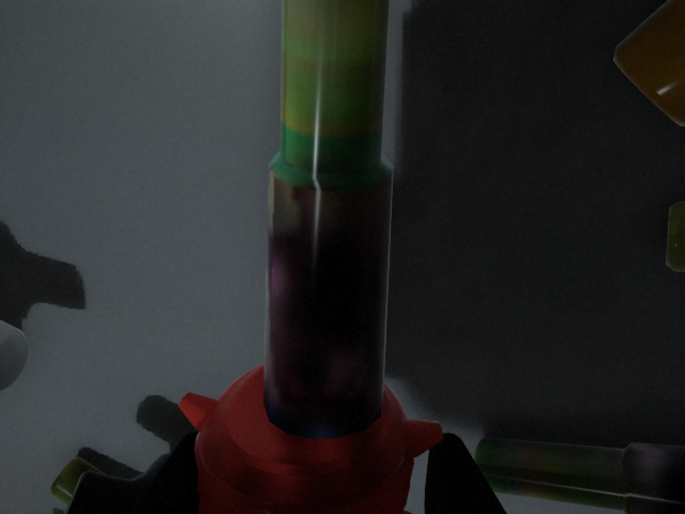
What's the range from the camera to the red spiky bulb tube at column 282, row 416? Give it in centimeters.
Roughly 8.0 centimeters from the viewpoint.
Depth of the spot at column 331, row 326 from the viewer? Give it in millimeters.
About 73 millimeters from the camera.
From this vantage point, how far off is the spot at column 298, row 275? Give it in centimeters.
7.1 centimeters from the camera.
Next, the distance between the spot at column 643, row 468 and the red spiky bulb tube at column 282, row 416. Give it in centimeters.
It's about 6.2 centimeters.
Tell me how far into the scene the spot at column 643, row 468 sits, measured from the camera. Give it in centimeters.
Roughly 11.3 centimeters from the viewpoint.
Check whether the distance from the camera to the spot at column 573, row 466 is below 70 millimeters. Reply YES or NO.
NO
